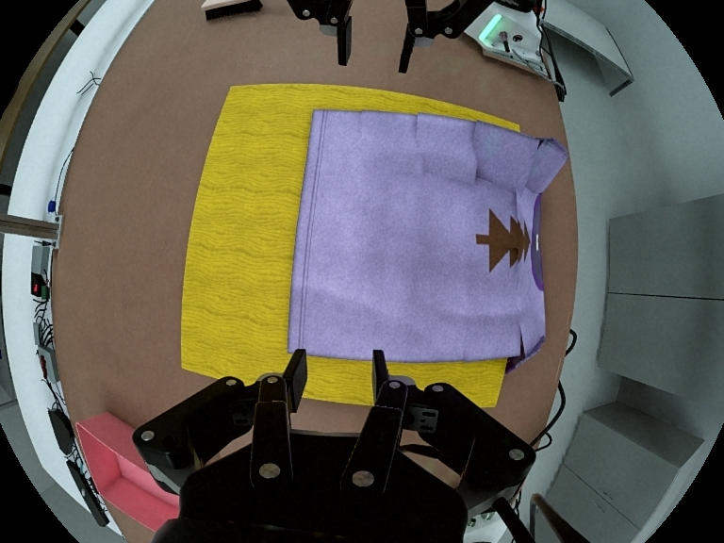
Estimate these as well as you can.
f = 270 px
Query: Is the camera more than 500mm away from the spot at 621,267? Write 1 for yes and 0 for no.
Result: 1
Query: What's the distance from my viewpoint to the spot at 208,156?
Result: 308mm
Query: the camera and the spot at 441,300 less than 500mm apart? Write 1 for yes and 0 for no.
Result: 1
